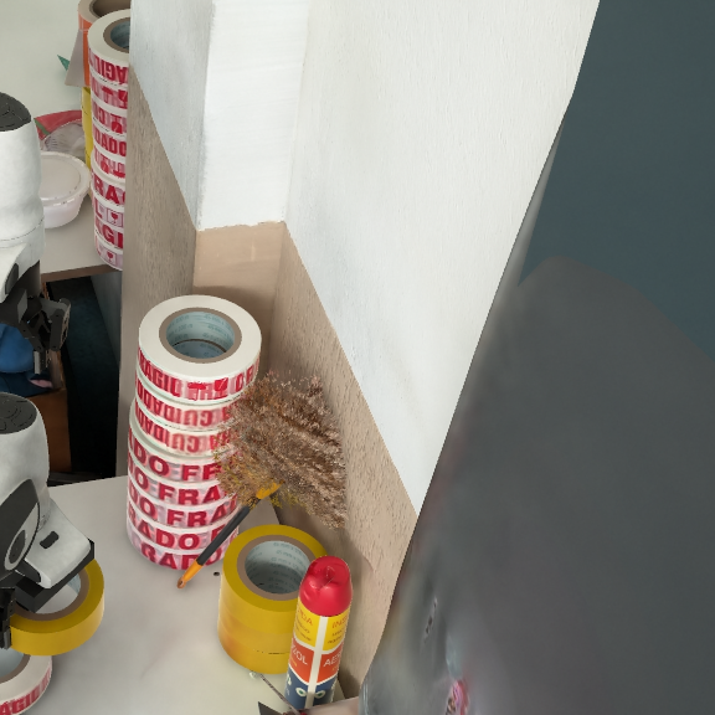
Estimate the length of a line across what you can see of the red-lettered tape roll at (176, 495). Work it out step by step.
True size ≈ 11.8 cm
Edge pixels: (127, 462), (215, 501)
Size in the image = √((215 - 127)² + (501 - 462)²) = 96 px
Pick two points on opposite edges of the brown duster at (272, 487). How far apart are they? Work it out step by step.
True size ≈ 15.6 cm
Edge pixels: (214, 473), (347, 506)
Size in the image = √((347 - 214)² + (506 - 473)²) = 137 px
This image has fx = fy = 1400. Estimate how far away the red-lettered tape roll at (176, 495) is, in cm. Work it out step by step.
Depth = focal length × true size / size in the image = 1400 × 11.8 / 96 = 172.1 cm
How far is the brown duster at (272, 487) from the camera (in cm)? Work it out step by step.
Depth = focal length × true size / size in the image = 1400 × 15.6 / 137 = 159.4 cm
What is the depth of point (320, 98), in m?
1.467
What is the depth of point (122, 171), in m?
2.027
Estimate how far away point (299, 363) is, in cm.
167.8
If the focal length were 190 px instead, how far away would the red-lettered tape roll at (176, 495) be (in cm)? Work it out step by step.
Depth = focal length × true size / size in the image = 190 × 11.8 / 96 = 23.4 cm
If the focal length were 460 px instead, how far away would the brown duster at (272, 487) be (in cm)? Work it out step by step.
Depth = focal length × true size / size in the image = 460 × 15.6 / 137 = 52.4 cm
